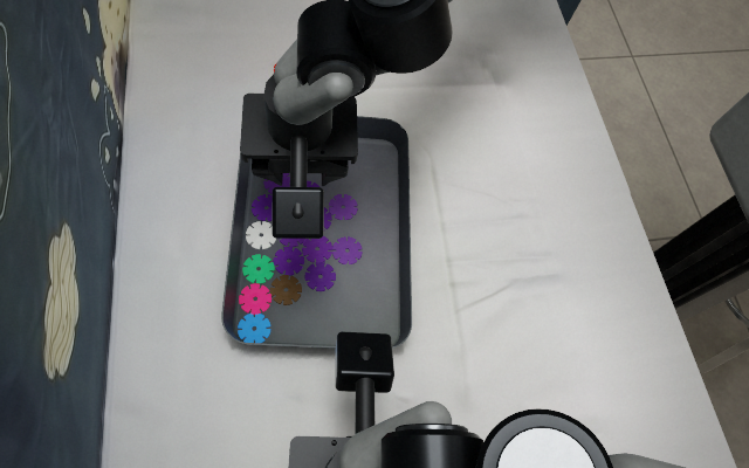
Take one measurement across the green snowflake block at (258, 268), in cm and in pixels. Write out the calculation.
Real size ≈ 3.1 cm
Opposite edges: (248, 279), (269, 258)
Size in pixels = √((269 - 248)² + (279 - 258)²) = 30 px
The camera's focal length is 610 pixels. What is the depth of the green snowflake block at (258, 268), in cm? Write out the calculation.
Distance from the camera = focal length · real size / size in pixels = 610 · 3.1 / 30 = 63.0 cm
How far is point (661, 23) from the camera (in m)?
1.95
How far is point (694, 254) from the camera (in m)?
0.91
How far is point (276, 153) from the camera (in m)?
0.53
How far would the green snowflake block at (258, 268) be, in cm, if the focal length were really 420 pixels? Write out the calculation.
Distance from the camera = focal length · real size / size in pixels = 420 · 3.1 / 30 = 43.4 cm
